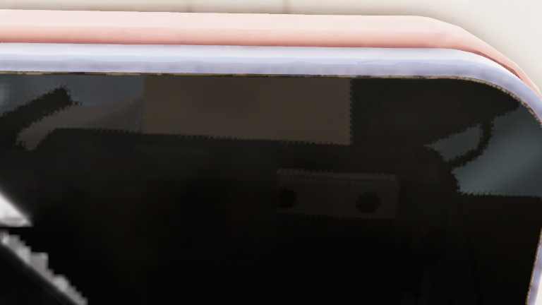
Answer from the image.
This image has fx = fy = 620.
> depth of point (26, 279)
A: 4.2 centimetres B: 6.2 centimetres C: 9.0 centimetres
B
> How far does the camera sit from point (442, 255)?
A: 6.1 centimetres B: 3.0 centimetres C: 25.0 centimetres D: 12.4 centimetres
A
> how far apart point (51, 61) and point (26, 279)
A: 10.7 centimetres B: 1.0 centimetres C: 4.9 centimetres D: 2.3 centimetres
D
> How far is point (137, 30) from me, looking through this camera?
A: 5.8 centimetres B: 2.7 centimetres
A
> How far into the scene is point (51, 61), counting from the camera?
A: 1.3 centimetres B: 5.4 centimetres C: 3.3 centimetres D: 2.1 centimetres
B
> In the actual world, point (442, 255) is how far from point (63, 12)?
A: 0.5 centimetres B: 4.6 centimetres C: 1.0 centimetres D: 2.2 centimetres
B
> Would you say point (452, 286) lies more than 16 centimetres from where the camera is?
A: No B: Yes
A
> Camera distance of point (392, 231)?
A: 6.0 centimetres B: 4.2 centimetres
A
